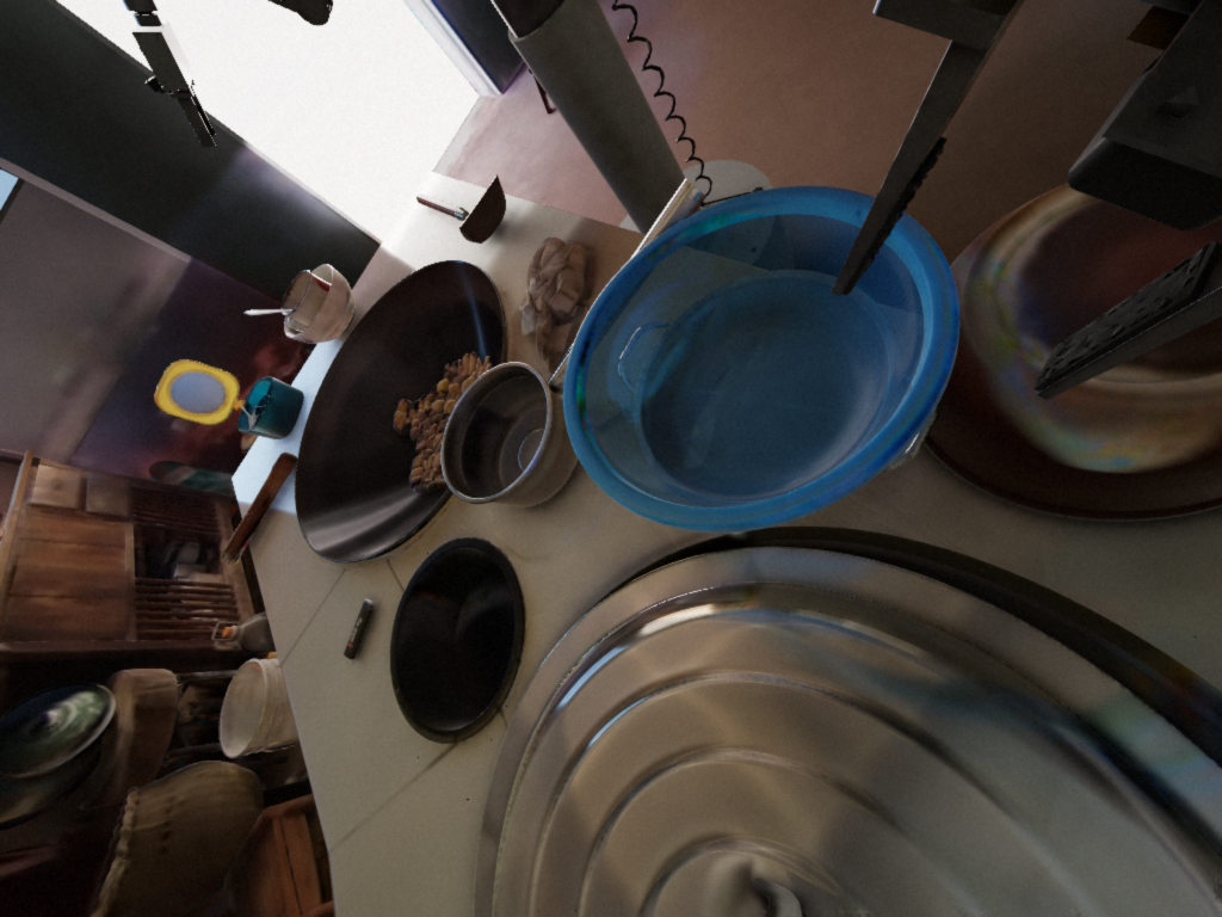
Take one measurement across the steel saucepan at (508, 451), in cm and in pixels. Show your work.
Actual size ≈ 17.3 cm
Edges: (504, 363), (511, 506)
Size in the image = √((511 − 504)² + (506 − 363)²) = 143 px
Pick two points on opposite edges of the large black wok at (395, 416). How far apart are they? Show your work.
Actual size ≈ 57.7 cm
Edges: (336, 562), (459, 260)
Size in the image = √((459 − 336)² + (562 − 260)²) = 326 px
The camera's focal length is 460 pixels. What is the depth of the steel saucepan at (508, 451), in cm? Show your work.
Depth = focal length × actual size ÷ size in the image = 460 × 17.3 ÷ 143 = 55.7 cm
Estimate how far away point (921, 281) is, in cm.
28.3
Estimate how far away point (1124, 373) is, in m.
0.239
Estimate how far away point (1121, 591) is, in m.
0.289
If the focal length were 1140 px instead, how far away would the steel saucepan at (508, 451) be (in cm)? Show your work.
Depth = focal length × actual size ÷ size in the image = 1140 × 17.3 ÷ 143 = 137.9 cm
